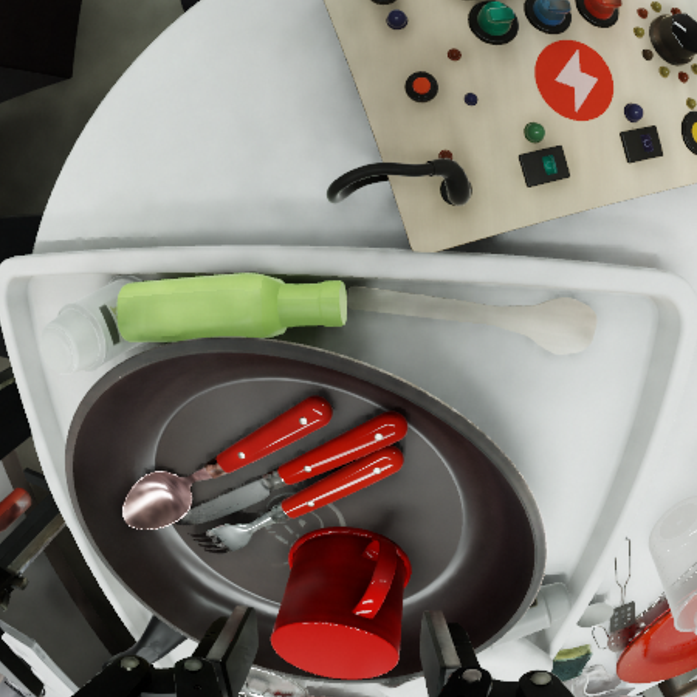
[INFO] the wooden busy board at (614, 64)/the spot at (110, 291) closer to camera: the wooden busy board at (614, 64)
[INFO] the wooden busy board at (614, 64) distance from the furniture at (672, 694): 53.9 inches
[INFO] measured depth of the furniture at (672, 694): 24.3 inches
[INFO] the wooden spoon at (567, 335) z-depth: 8.2 inches
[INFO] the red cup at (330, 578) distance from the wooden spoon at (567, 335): 7.8 inches
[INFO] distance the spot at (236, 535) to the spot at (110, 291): 7.2 inches
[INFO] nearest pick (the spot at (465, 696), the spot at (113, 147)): the spot at (465, 696)
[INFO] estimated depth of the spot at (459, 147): 6.5 inches
